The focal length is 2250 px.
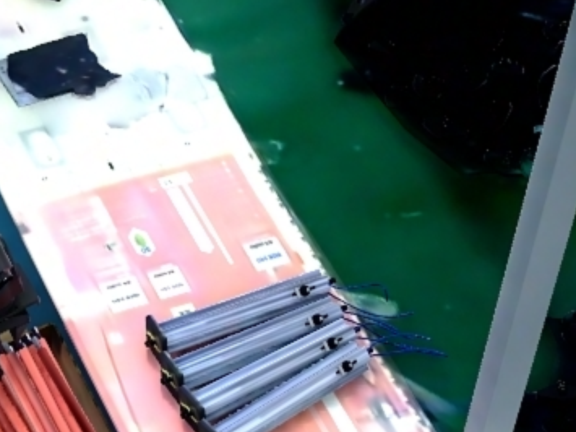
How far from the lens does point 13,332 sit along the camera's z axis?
2.77m

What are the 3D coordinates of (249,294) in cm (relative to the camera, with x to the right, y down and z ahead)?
(-4.9, 10.0, 285.1)

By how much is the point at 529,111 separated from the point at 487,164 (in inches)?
4.45

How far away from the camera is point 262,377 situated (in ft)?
9.05

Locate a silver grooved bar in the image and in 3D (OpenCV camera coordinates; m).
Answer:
[237,307], at (-0.063, 0.115, 2.826)

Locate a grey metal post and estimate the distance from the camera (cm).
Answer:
[523,293], 235.3 cm

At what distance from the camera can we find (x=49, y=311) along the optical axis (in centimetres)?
381.1

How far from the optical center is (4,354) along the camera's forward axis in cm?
281.8

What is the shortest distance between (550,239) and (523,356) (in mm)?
194

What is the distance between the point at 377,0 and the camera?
128.14 inches

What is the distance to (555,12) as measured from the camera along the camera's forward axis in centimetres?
322.5

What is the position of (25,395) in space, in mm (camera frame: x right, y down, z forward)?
(-325, 222, 2779)

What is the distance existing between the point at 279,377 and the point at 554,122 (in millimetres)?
702

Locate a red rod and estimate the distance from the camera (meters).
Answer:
(36, 403), 2.760 meters

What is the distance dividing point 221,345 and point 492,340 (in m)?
0.46

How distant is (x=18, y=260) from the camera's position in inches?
152.77

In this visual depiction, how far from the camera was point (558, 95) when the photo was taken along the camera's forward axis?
216.6cm
